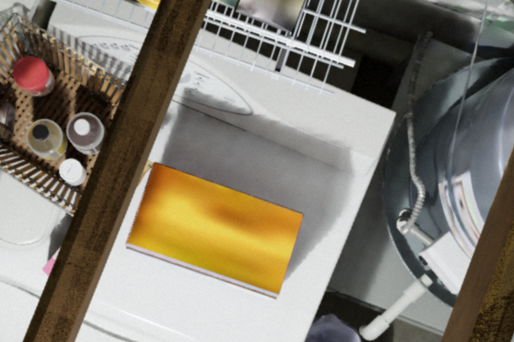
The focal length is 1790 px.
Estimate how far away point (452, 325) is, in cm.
190.5
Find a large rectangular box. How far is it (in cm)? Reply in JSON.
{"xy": [242, 239], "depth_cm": 310.3}
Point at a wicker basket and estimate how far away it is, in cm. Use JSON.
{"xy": [68, 202], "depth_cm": 326.3}
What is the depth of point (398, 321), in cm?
432.9
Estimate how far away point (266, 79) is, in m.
3.328
